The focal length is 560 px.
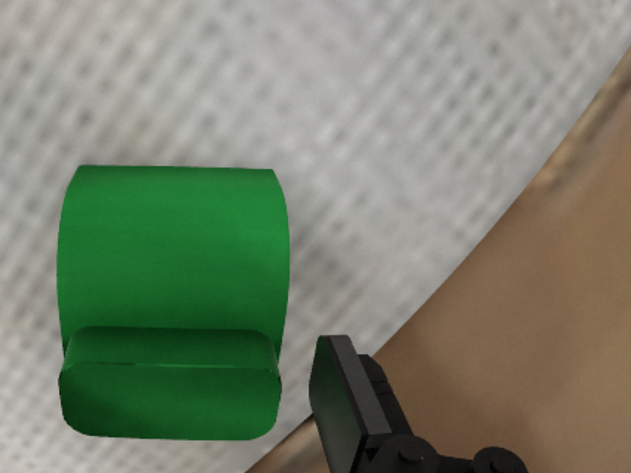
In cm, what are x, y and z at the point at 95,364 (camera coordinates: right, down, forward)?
(-5.3, 3.2, 12.8)

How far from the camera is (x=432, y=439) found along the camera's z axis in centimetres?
16.6

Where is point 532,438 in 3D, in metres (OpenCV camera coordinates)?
(0.062, 0.053, 0.139)

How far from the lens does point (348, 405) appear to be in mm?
115

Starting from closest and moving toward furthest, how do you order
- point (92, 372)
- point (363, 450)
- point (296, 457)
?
point (363, 450)
point (92, 372)
point (296, 457)

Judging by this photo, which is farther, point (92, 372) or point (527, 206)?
point (527, 206)

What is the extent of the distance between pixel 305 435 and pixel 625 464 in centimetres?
13.4

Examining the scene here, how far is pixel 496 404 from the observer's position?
0.511 feet

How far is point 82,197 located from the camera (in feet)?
0.465

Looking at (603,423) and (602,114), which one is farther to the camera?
(602,114)

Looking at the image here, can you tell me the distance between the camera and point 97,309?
13.9 cm

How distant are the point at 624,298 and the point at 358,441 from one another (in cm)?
8.7

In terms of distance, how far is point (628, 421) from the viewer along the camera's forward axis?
0.394 feet

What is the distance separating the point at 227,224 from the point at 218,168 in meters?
0.030

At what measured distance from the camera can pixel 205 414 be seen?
0.142 metres

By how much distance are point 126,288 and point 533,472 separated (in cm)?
11.9

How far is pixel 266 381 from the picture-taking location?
0.140 meters
